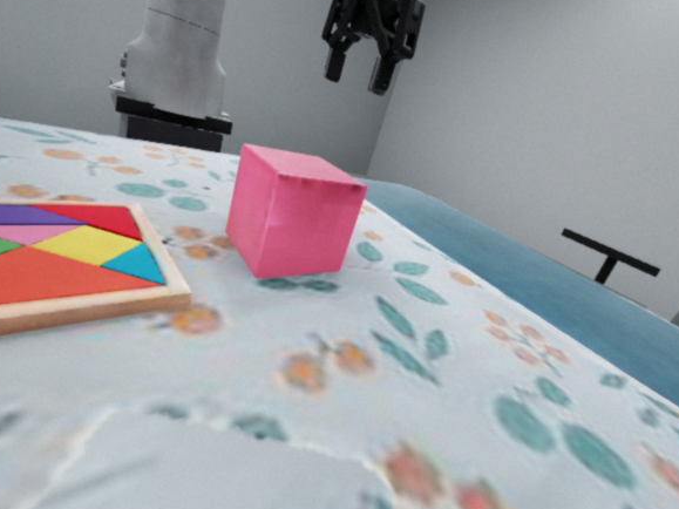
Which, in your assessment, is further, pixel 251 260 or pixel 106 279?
pixel 251 260

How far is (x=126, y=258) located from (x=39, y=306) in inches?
1.92

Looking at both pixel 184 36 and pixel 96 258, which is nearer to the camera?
pixel 96 258

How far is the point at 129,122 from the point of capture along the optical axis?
55.9 cm

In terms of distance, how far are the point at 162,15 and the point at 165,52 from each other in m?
0.050

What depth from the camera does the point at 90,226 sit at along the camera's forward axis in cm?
22.0

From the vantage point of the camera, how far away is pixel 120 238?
0.711 ft

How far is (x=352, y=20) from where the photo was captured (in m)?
0.396

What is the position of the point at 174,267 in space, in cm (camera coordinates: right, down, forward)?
(-9.0, 0.6, 20.5)

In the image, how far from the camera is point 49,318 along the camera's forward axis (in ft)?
0.514

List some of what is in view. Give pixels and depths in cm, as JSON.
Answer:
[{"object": "pink cube", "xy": [316, 231], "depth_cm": 23.7}, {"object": "puzzle tray", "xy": [15, 314], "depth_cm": 15.0}]

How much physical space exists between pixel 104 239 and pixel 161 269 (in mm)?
41

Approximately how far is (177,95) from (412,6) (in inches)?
16.28

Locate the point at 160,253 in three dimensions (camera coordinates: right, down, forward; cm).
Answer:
(-10.2, -0.1, 21.4)

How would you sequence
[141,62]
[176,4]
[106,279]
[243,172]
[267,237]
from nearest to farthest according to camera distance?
1. [106,279]
2. [267,237]
3. [243,172]
4. [176,4]
5. [141,62]

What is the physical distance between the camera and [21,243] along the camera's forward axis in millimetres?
190

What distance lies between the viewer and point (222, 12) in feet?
1.862

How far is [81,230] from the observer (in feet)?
0.702
